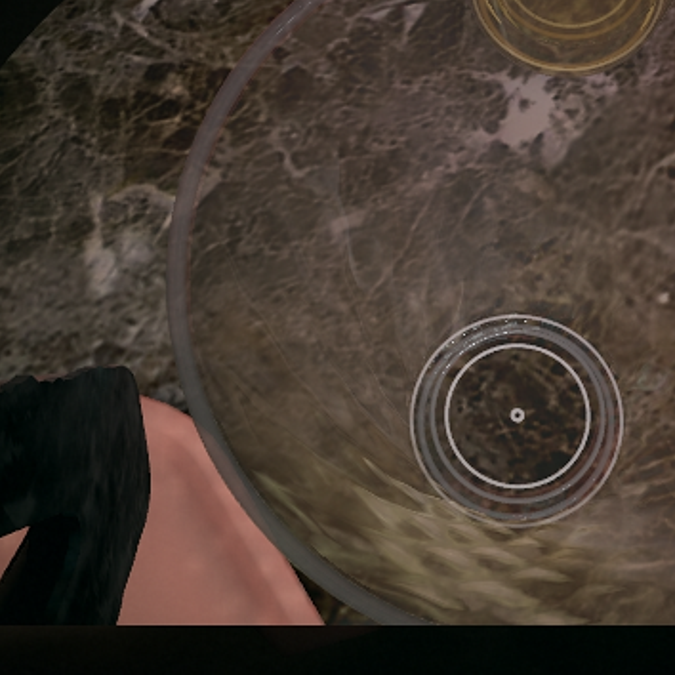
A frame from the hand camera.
How much left-right adjustment before the fingers are lined up with the spot at (x=300, y=607)? Taken left-right from the claw, the spot at (x=300, y=607) is located 1.9 inches to the left.
Approach-axis distance from fingertips to the spot at (x=300, y=607), please. Looking down the gripper's axis, the fingertips are behind the spot at (x=300, y=607) by 3.4 inches.
